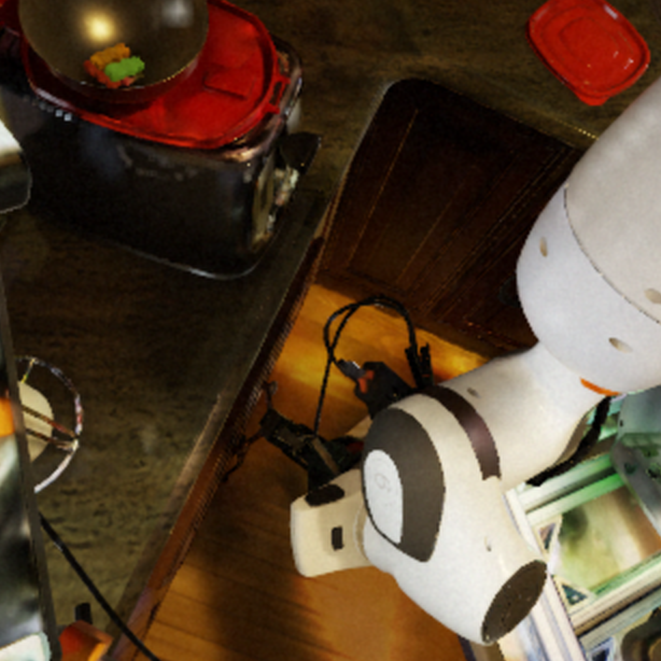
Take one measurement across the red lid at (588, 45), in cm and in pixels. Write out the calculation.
Actual span ≈ 15.9 cm
Endpoints: (546, 2), (629, 86)
Apparent span = √((629 - 546)² + (86 - 2)²) = 118 px
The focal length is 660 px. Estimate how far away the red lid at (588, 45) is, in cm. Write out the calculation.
Distance from the camera = focal length · actual span / apparent span = 660 · 15.9 / 118 = 88.9 cm
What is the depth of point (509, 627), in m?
0.47
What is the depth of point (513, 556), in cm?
45.6
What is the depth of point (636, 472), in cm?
75.3
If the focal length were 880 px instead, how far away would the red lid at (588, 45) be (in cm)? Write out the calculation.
Distance from the camera = focal length · actual span / apparent span = 880 · 15.9 / 118 = 118.6 cm
